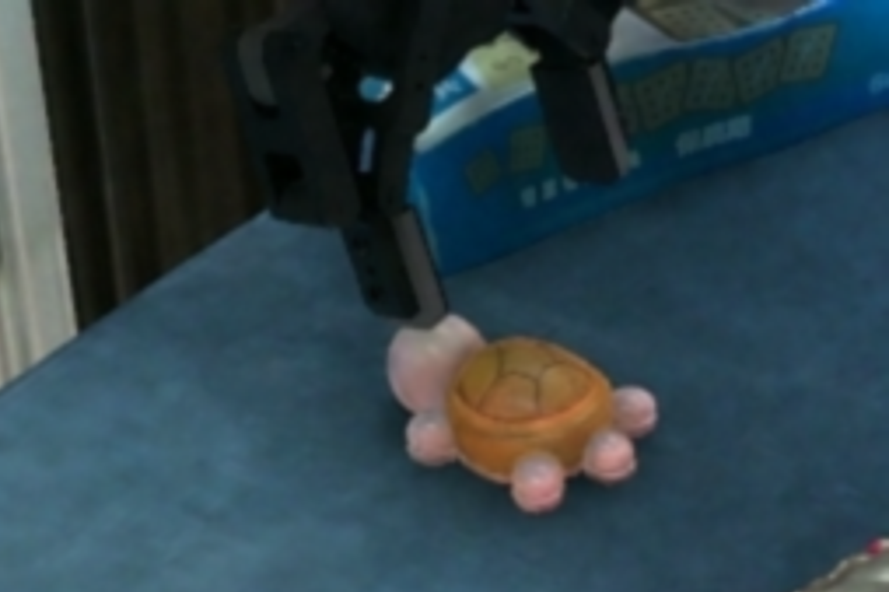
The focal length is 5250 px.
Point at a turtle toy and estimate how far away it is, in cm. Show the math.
Pixel: (554, 425)
Opposite edges: (388, 358), (633, 469)
Apparent size = √((633 − 388)² + (469 − 358)²) = 269 px
True size ≈ 8.2 cm
Distance = focal length × true size ÷ apparent size = 5250 × 8.2 ÷ 269 = 160.0 cm
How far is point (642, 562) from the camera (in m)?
1.498
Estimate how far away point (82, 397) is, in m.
1.591
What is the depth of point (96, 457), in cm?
156.8
